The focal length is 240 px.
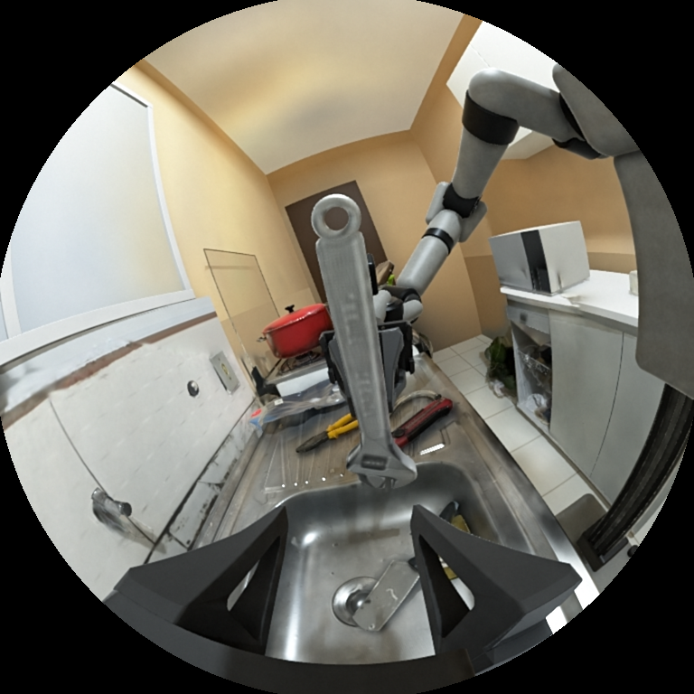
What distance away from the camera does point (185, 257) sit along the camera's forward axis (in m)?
0.613

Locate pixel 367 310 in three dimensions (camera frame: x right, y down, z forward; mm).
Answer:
(13, -23, 152)

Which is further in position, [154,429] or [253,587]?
[154,429]

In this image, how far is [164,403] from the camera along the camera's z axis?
0.396 meters

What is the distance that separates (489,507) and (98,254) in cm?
79.3

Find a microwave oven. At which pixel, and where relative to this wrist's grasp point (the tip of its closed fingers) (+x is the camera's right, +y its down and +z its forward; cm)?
(547, 265), offset (77.8, -39.5, 59.6)

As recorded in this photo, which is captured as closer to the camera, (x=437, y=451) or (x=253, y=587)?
(x=253, y=587)

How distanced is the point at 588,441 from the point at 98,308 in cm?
160.9

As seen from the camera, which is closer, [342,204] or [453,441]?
[342,204]

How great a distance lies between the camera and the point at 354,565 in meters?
0.293

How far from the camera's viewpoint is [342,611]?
0.212 metres

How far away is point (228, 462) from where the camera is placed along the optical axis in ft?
1.702

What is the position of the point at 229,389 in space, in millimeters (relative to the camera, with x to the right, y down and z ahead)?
(-337, 120, 635)

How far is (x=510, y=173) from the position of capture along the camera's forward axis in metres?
1.061

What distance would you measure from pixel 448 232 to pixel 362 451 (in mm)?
404

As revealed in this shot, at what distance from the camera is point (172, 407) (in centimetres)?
41.3

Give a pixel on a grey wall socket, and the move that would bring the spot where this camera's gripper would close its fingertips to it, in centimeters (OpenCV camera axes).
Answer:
(225, 372), offset (-35.3, -0.2, 55.4)

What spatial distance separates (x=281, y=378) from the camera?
2.575ft

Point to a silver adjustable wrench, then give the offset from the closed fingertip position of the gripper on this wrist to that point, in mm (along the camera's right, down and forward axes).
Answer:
[352, 338], offset (3, -82, 72)

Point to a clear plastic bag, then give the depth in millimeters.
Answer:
(276,411), 619 millimeters

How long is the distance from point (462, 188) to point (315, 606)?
76.7cm
